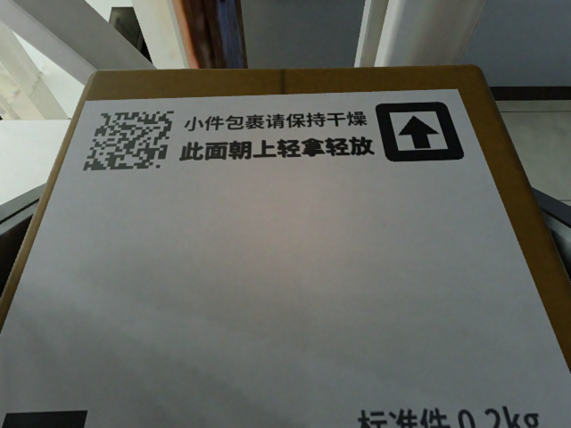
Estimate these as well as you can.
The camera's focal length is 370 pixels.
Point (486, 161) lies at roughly 0.064 m from the camera.
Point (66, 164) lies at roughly 0.065 m from the camera.
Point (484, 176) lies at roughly 0.062 m from the camera.
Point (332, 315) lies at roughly 0.051 m from the camera.
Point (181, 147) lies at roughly 0.067 m from the camera.
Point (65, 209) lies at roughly 0.060 m from the camera.
